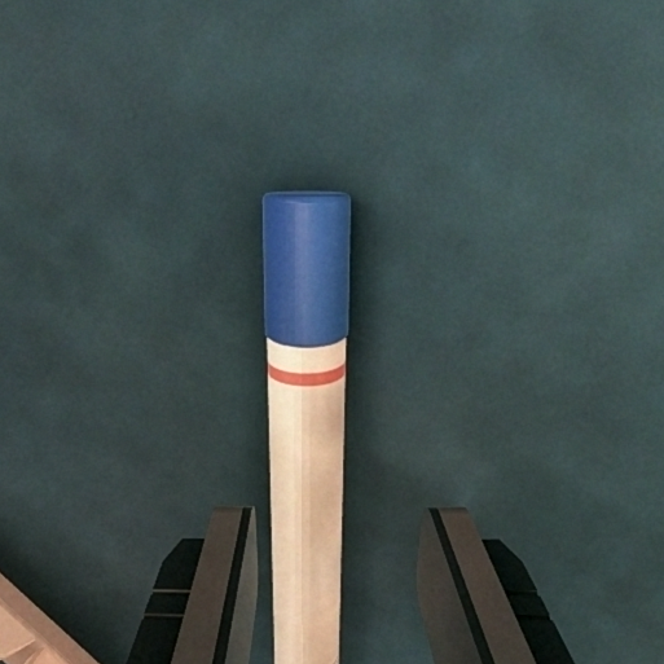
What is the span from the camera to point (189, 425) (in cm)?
14.1

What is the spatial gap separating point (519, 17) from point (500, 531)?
0.122 meters

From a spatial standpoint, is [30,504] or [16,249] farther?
[30,504]

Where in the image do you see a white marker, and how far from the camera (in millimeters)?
[316, 542], 126 millimeters

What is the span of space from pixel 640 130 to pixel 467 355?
0.059 metres

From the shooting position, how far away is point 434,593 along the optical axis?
8.7 centimetres

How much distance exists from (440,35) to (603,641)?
16.1cm

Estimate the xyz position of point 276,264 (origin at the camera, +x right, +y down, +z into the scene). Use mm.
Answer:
(-12, -14, 106)

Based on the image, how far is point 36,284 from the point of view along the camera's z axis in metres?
0.132

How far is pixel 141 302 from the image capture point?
0.430 ft

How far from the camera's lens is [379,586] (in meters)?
0.151

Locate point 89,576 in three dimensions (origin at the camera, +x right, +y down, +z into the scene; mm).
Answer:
(-76, 77, 161)

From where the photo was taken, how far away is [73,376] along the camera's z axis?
0.458ft

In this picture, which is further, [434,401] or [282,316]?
[434,401]

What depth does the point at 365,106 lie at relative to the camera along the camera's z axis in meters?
0.112

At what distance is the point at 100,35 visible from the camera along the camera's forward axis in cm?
11.2

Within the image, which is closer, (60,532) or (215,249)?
(215,249)

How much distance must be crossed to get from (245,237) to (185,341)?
32 mm
